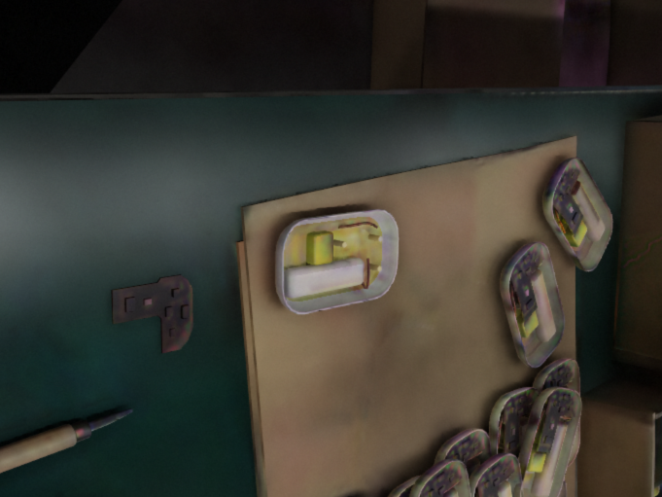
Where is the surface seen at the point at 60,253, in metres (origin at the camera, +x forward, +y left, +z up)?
(0.420, 0.121, -0.002)

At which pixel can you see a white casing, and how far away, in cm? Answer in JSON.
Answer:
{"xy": [332, 249], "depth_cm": 51.7}

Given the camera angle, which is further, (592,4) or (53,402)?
(592,4)

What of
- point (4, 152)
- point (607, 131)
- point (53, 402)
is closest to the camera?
point (4, 152)

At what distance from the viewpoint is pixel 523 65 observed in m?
1.268

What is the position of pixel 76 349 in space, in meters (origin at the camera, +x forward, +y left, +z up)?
(0.433, 0.117, -0.047)

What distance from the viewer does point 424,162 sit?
1.902ft

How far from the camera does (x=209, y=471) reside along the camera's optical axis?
19.66 inches

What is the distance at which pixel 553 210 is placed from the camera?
66.6 centimetres

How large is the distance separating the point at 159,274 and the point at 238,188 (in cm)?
6.2

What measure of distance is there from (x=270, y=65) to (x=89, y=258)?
103.9 centimetres

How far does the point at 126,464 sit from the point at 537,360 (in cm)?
32.2

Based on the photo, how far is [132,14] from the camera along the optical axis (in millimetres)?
1259

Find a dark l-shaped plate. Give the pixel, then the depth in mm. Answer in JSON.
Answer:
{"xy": [128, 301], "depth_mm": 445}

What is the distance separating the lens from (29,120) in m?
0.401

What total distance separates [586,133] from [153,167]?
36.5cm

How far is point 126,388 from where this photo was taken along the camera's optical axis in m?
0.456

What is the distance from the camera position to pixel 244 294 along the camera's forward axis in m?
0.495

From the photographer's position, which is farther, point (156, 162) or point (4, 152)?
point (156, 162)
